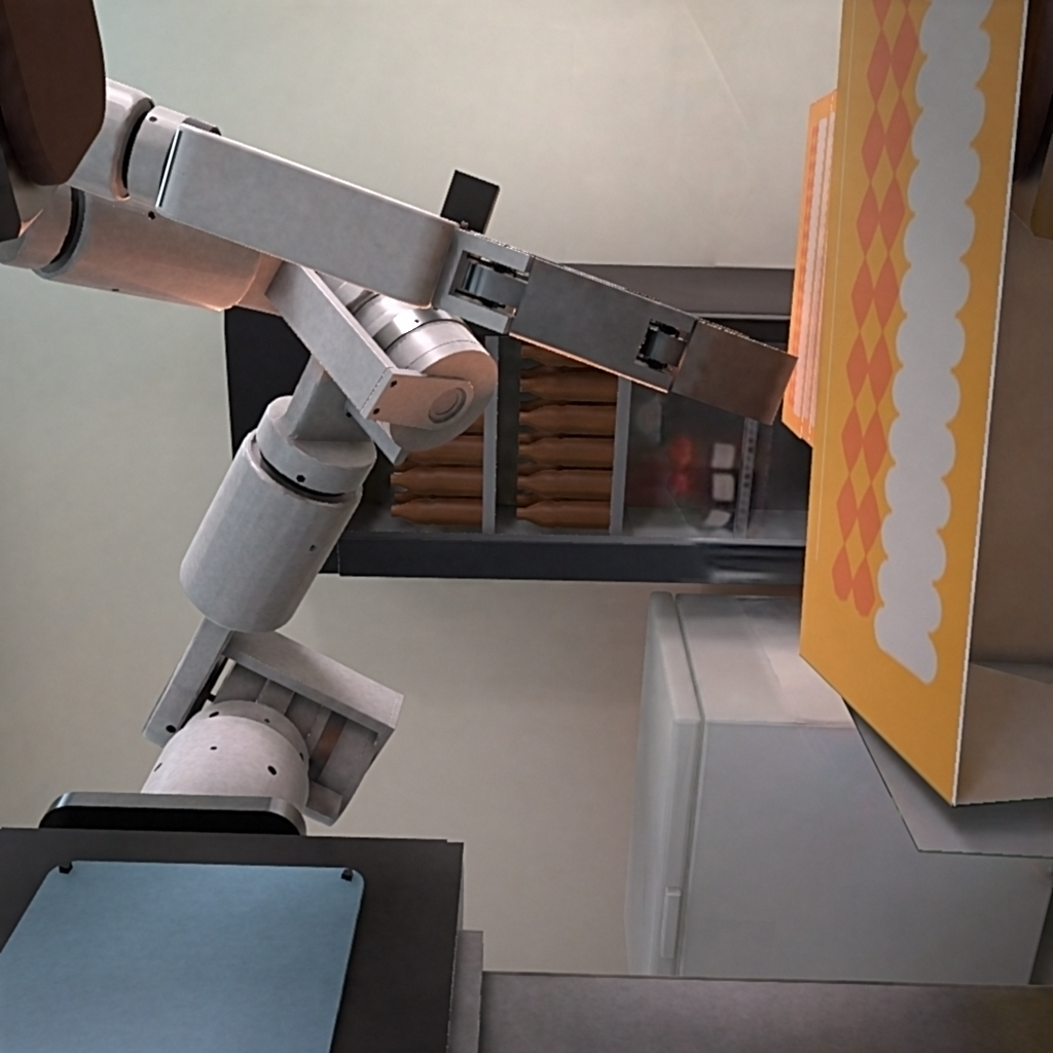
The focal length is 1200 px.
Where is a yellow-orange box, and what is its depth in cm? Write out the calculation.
Position in the image: (824, 119)
Edges: (792, 430), (820, 99)
Size in the image = sqrt((820 - 792)^2 + (430 - 99)^2) = 332 px
Real size: about 17.1 cm
Depth = focal length * real size / size in the image = 1200 * 17.1 / 332 = 61.8 cm
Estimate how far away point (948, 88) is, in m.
0.122
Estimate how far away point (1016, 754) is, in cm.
13.0
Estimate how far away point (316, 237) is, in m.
0.518
